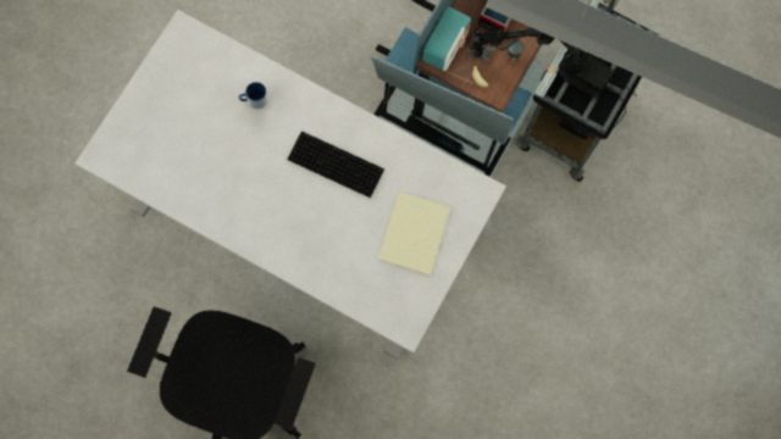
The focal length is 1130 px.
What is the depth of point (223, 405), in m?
4.392
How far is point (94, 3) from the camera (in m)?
5.329
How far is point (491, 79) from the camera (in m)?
4.588
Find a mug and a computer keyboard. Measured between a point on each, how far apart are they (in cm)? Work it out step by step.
Mug: pixel (255, 99), depth: about 446.1 cm
Computer keyboard: pixel (344, 173), depth: about 438.0 cm
Gap in the image plane: about 46.2 cm
Depth gap = 446.1 - 438.0 = 8.1 cm
Total distance = sqrt(gap in the image plane^2 + depth gap^2) = sqrt(46.2^2 + 8.1^2) = 46.9 cm
